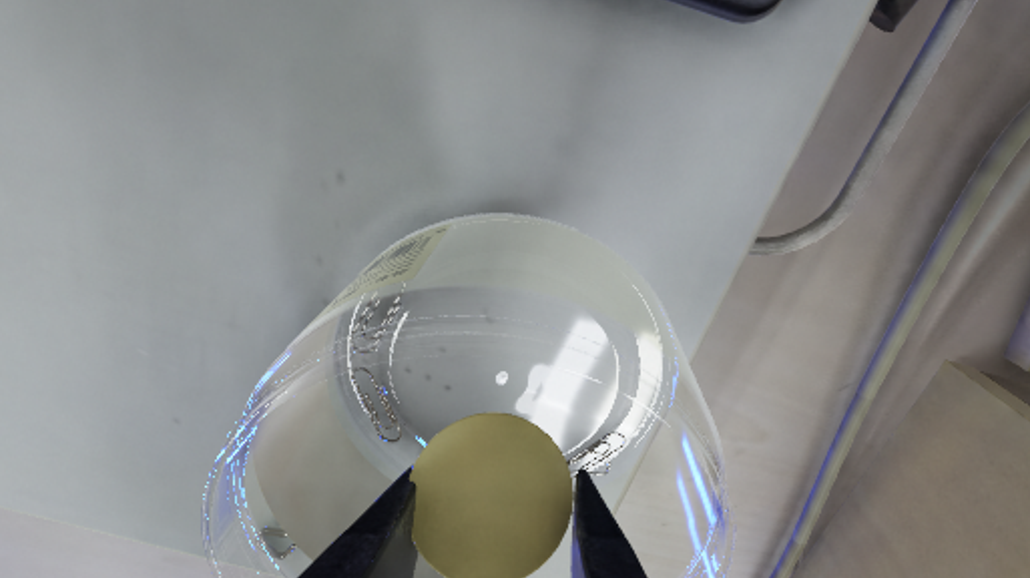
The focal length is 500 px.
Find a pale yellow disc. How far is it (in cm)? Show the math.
Position in the image: (488, 460)
Edges: (415, 502), (573, 496)
Apparent size = sqrt((573 - 415)^2 + (502 - 496)^2) = 158 px
True size ≈ 3.0 cm
Distance = focal length * true size / apparent size = 500 * 3.0 / 158 = 9.5 cm
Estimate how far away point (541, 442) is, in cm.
9.9
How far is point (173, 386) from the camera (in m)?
0.15
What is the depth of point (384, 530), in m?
0.08
